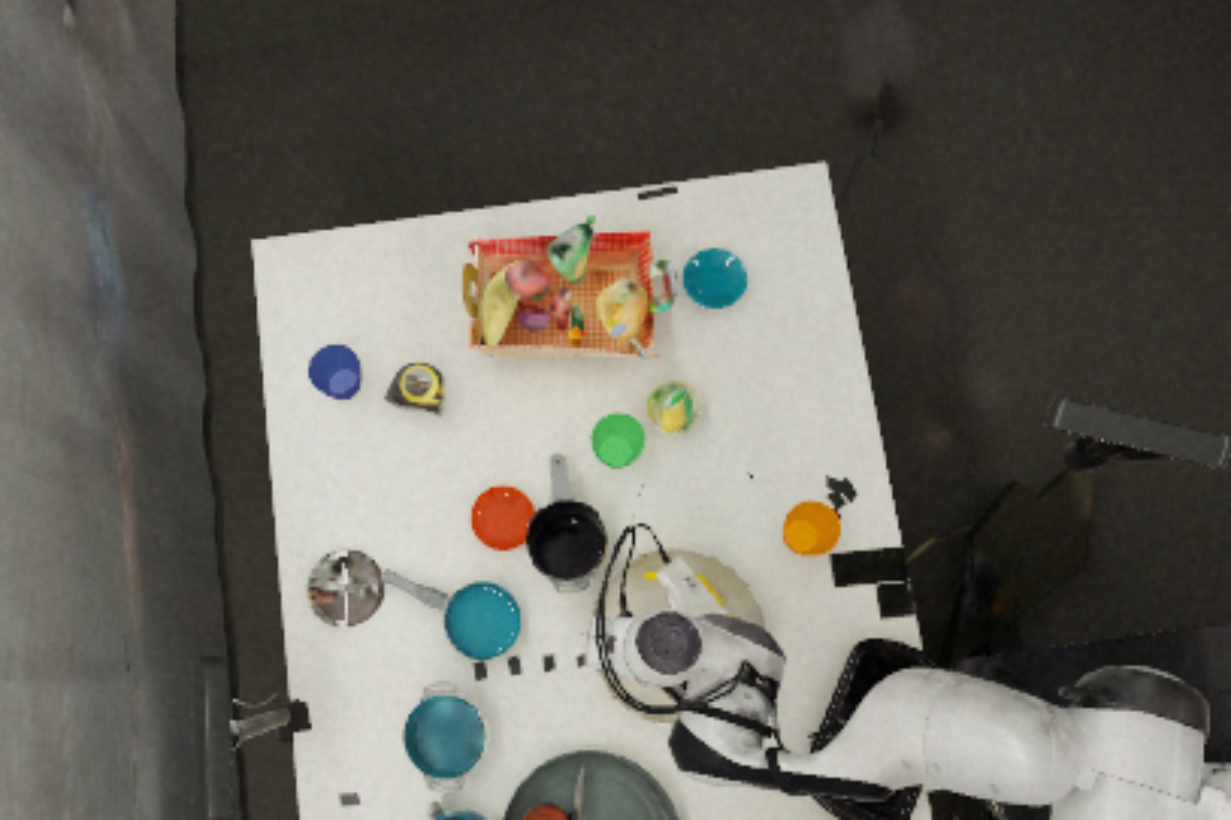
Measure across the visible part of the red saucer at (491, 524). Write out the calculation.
True size: about 9.4 cm
Opposite edges: (491, 547), (510, 487)
Size in the image = sqrt((510 - 491)^2 + (547 - 487)^2) = 63 px
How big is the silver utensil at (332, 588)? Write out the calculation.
True size: about 11.6 cm
Opposite edges: (305, 588), (383, 588)
Size in the image = 383 - 305 = 78 px
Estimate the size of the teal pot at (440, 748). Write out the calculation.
True size: about 11.5 cm
Opposite edges: (422, 771), (466, 702)
Size in the image = sqrt((466 - 422)^2 + (771 - 702)^2) = 82 px
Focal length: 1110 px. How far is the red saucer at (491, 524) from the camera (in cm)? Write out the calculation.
Distance = focal length * true size / size in the image = 1110 * 9.4 / 63 = 165.6 cm
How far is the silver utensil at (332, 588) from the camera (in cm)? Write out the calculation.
Distance = focal length * true size / size in the image = 1110 * 11.6 / 78 = 165.1 cm
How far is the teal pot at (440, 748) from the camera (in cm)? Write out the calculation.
Distance = focal length * true size / size in the image = 1110 * 11.5 / 82 = 155.7 cm
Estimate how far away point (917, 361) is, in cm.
243.7
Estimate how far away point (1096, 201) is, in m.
2.486
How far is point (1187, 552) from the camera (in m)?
2.322
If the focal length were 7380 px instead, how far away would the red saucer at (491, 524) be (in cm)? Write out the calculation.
Distance = focal length * true size / size in the image = 7380 * 9.4 / 63 = 1101.1 cm
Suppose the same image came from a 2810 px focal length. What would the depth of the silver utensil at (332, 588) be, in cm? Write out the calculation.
Distance = focal length * true size / size in the image = 2810 * 11.6 / 78 = 417.9 cm
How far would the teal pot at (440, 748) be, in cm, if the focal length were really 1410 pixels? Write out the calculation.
Distance = focal length * true size / size in the image = 1410 * 11.5 / 82 = 197.7 cm
